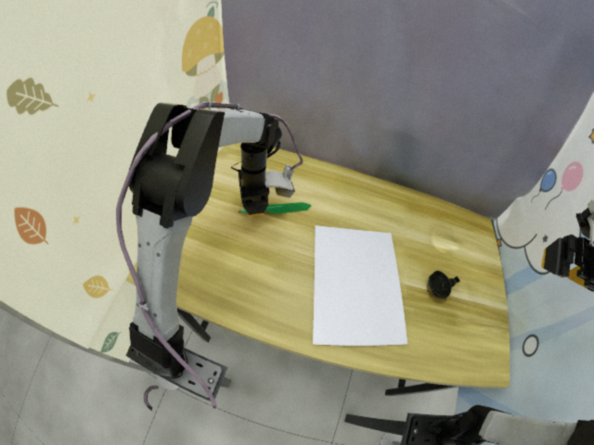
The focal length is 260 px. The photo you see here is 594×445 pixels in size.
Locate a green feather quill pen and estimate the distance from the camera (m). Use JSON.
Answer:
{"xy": [288, 206], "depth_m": 0.703}

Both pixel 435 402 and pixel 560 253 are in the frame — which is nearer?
pixel 560 253

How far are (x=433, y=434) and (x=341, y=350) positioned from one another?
0.291 meters

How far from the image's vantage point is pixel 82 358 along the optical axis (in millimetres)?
909

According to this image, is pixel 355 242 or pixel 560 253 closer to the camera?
pixel 560 253

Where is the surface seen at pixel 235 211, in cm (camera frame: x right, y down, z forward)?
(-16.4, -2.8, 67.7)

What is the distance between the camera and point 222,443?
82.1 centimetres

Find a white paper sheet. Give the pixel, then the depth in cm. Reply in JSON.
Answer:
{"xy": [365, 313], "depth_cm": 53.8}

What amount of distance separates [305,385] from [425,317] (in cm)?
77.1

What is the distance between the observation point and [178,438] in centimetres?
79.5

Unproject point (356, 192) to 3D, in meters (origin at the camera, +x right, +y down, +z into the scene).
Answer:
(0.182, -0.092, 0.773)

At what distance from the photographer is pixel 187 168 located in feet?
0.835

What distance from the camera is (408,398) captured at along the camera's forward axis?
1.014 m

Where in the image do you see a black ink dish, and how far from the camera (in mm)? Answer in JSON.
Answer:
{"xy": [439, 280], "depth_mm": 604}

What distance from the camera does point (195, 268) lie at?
0.564 m

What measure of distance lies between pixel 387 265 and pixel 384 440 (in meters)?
0.966

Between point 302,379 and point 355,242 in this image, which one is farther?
point 302,379

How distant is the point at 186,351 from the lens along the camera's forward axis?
438 millimetres

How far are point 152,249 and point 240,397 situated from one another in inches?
40.48

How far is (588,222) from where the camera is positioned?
231 mm
